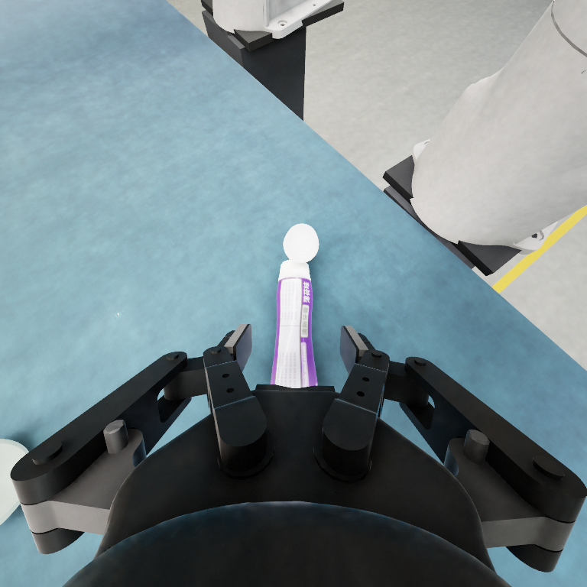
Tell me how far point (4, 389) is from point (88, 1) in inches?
27.18

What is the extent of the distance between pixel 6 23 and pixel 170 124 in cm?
43.2

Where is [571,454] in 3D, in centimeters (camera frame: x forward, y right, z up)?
(18.4, 24.3, -14.1)

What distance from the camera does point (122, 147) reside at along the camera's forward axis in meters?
0.292

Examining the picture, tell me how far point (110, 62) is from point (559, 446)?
0.763 meters

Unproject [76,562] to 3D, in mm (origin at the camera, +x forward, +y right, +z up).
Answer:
(166, -171, -213)

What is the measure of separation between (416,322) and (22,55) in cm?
74.1

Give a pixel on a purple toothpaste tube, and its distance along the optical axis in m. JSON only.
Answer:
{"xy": [296, 346], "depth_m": 0.182}

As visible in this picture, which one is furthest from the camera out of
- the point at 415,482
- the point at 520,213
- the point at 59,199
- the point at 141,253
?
the point at 59,199

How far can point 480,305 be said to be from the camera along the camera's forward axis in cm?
22.3

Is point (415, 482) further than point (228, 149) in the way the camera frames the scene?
No

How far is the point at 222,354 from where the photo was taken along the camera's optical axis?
0.338 ft

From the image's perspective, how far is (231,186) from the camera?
10.68 inches

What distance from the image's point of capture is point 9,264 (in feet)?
0.795

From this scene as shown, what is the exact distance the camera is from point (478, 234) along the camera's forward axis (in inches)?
8.85

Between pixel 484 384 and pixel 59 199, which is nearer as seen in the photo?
pixel 484 384

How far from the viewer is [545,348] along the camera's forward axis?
209mm

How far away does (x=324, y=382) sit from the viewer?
20.3cm
